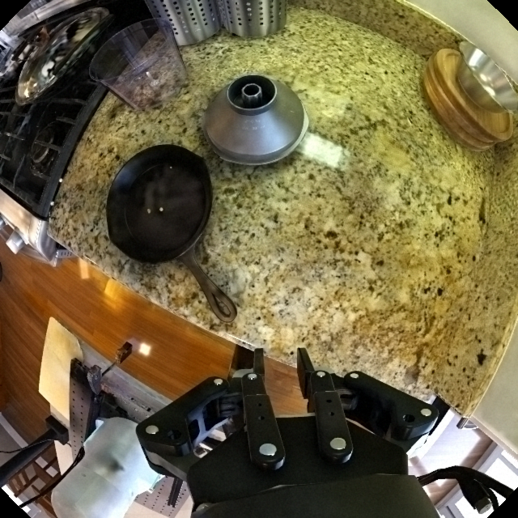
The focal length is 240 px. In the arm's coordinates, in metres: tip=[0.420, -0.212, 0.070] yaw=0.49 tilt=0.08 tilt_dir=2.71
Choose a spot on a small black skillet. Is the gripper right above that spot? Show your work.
Small black skillet: at (157, 185)
Going straight down, the gripper lands at: (276, 315)
Gap right in the image ≈ -0.164 m
Gap up in the image ≈ 0.175 m
Image right, in the arm's axes = (cos(yaw), sin(yaw)) = (cos(0.49), sin(0.49)) = (0.882, 0.471)
Image up, in the arm's axes = (-sin(yaw), cos(yaw)) = (-0.471, 0.882)
Move = gap right × image right + gap up × image up = -0.164 × (0.882, 0.471) + 0.175 × (-0.471, 0.882) = (-0.227, 0.077) m
New position = tip + move = (0.420, -0.212) + (-0.227, 0.077) = (0.193, -0.135) m
Distance to move = √((-0.227)² + 0.077²) = 0.240 m
Lined up (within 0.02 m)? 0.240 ≥ 0.02, so no
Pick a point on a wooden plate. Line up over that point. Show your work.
Wooden plate: at (447, 128)
Going straight down, the gripper lands at: (276, 315)
Gap right in the image ≈ 0.302 m
Gap up in the image ≈ 0.298 m
Image right, in the arm's axes = (cos(yaw), sin(yaw)) = (cos(0.49), sin(0.49)) = (0.882, 0.471)
Image up, in the arm's axes = (-sin(yaw), cos(yaw)) = (-0.471, 0.882)
Move = gap right × image right + gap up × image up = 0.302 × (0.882, 0.471) + 0.298 × (-0.471, 0.882) = (0.126, 0.405) m
New position = tip + move = (0.420, -0.212) + (0.126, 0.405) = (0.546, 0.193) m
Distance to move = √(0.126² + 0.405²) = 0.424 m
Lined up to begin with (within 0.02 m)? 0.424 ≥ 0.02, so no
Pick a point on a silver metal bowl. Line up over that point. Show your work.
Silver metal bowl: at (466, 88)
Going straight down, the gripper lands at: (276, 315)
Gap right in the image ≈ 0.292 m
Gap up in the image ≈ 0.329 m
Image right, in the arm's axes = (cos(yaw), sin(yaw)) = (cos(0.49), sin(0.49)) = (0.882, 0.471)
Image up, in the arm's axes = (-sin(yaw), cos(yaw)) = (-0.471, 0.882)
Move = gap right × image right + gap up × image up = 0.292 × (0.882, 0.471) + 0.329 × (-0.471, 0.882) = (0.103, 0.428) m
New position = tip + move = (0.420, -0.212) + (0.103, 0.428) = (0.523, 0.216) m
Distance to move = √(0.103² + 0.428²) = 0.440 m
Lined up to begin with (within 0.02 m)? 0.440 ≥ 0.02, so no
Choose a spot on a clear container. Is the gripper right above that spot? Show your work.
Clear container: at (151, 57)
Going straight down, the gripper lands at: (276, 315)
Gap right in the image ≈ -0.152 m
Gap up in the image ≈ 0.327 m
Image right, in the arm's axes = (cos(yaw), sin(yaw)) = (cos(0.49), sin(0.49)) = (0.882, 0.471)
Image up, in the arm's axes = (-sin(yaw), cos(yaw)) = (-0.471, 0.882)
Move = gap right × image right + gap up × image up = -0.152 × (0.882, 0.471) + 0.327 × (-0.471, 0.882) = (-0.288, 0.217) m
New position = tip + move = (0.420, -0.212) + (-0.288, 0.217) = (0.132, 0.005) m
Distance to move = √((-0.288)² + 0.217²) = 0.361 m
Lined up (within 0.02 m)? 0.361 ≥ 0.02, so no
